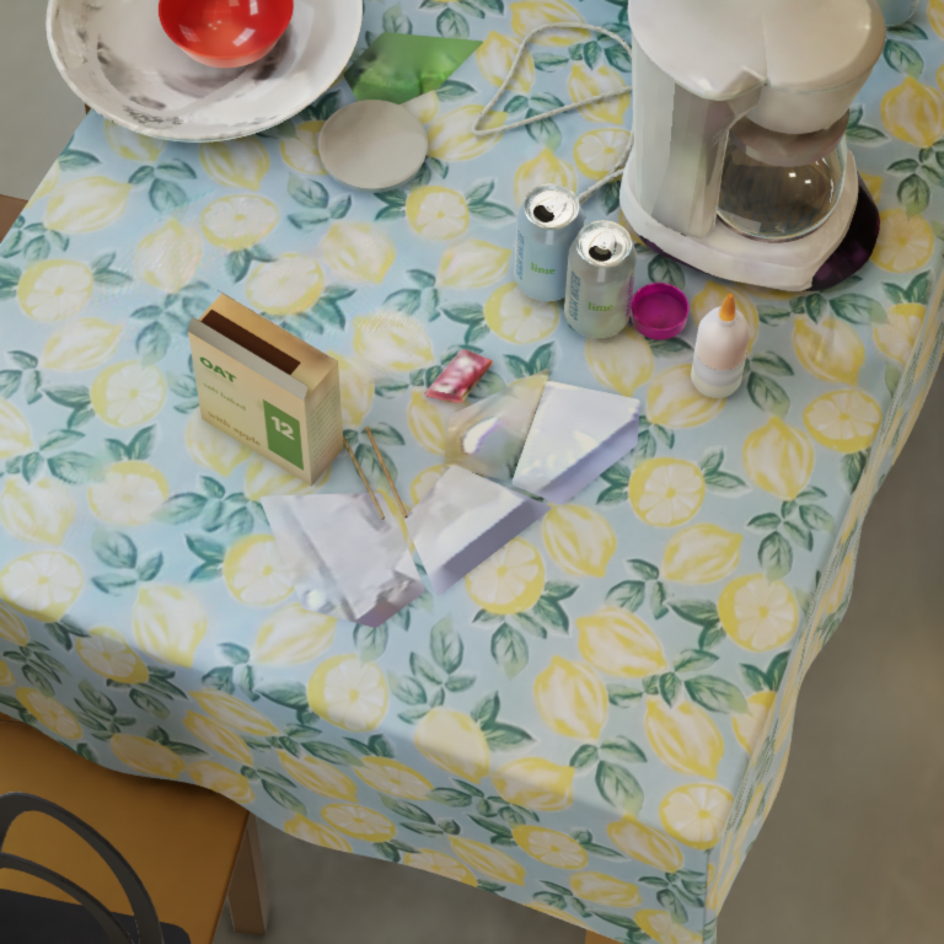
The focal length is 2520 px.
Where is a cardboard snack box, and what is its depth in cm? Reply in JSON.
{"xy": [288, 395], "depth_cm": 228.0}
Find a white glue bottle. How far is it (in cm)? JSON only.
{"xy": [722, 364], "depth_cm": 240.2}
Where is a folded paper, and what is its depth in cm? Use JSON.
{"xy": [559, 430], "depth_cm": 243.2}
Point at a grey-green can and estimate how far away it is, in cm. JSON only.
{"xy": [613, 253], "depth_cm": 239.7}
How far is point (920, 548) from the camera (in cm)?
323.2
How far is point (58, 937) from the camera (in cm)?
215.0
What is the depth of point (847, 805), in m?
3.052
